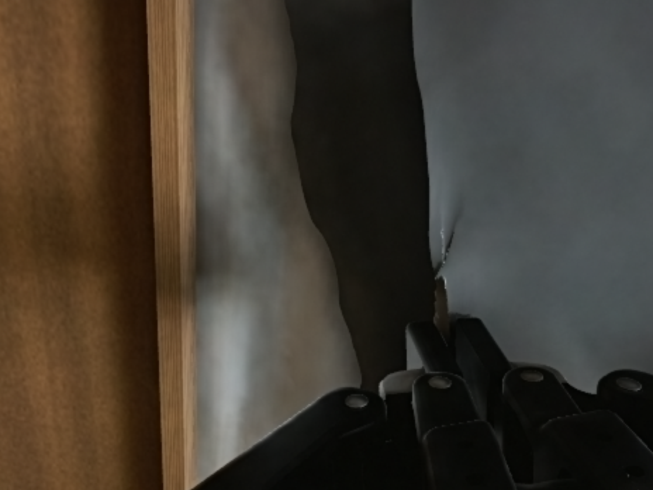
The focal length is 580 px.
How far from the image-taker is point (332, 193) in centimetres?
19.9

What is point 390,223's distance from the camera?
20.5 cm

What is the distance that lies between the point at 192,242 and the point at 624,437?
15.4 centimetres

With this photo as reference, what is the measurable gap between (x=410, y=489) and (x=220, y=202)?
0.127 m

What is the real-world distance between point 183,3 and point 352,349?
0.134 meters

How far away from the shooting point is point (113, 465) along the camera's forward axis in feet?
0.767

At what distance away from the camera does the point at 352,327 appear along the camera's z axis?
0.708 ft

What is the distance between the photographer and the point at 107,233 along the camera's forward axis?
204 millimetres

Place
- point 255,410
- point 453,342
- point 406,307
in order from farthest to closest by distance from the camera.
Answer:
point 255,410, point 406,307, point 453,342

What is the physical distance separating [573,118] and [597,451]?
0.091 meters

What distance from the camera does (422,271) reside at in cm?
21.2

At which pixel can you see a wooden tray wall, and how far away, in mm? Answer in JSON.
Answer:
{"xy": [175, 197], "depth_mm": 183}

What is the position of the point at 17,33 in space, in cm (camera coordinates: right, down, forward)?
(-9.4, -6.4, 18.4)

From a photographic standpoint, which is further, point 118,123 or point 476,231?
point 118,123

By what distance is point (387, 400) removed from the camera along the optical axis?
126 millimetres

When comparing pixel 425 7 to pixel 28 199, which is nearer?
pixel 425 7

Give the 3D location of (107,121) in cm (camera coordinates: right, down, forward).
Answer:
(-7.0, -4.0, 19.2)

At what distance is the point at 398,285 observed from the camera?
212mm
